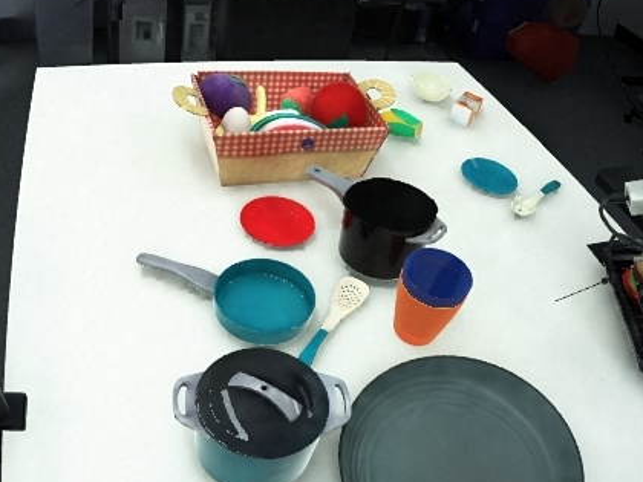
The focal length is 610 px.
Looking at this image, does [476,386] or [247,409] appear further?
[476,386]

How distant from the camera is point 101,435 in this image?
1.728ft

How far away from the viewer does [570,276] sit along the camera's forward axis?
2.702 ft

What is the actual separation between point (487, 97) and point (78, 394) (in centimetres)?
99.1

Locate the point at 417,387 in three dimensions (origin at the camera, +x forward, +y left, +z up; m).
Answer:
(0.629, -0.103, -0.156)

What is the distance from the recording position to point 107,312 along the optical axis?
2.089 feet

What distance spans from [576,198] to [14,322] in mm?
872

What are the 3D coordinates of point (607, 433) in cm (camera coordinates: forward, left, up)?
(62.6, -33.0, -22.5)

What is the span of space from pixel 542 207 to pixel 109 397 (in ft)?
2.329

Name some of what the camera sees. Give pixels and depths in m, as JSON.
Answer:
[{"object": "dark pot lid", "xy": [265, 390], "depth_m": 0.487}, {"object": "teal frying pan", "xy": [259, 303], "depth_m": 0.689}, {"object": "purple toy fruit", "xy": [212, 89], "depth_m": 0.822}, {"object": "teal pot", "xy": [256, 473], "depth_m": 0.480}, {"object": "black pot", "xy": [404, 221], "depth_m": 0.800}]

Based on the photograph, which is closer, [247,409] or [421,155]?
[247,409]

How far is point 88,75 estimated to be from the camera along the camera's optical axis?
1.017 meters

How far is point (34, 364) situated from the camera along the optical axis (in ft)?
1.851

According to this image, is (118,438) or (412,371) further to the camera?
(412,371)

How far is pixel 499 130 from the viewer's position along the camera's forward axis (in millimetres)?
1112

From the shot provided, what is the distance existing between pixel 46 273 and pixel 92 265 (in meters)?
0.056

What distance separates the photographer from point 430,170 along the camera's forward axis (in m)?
0.965

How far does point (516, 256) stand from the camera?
838 mm
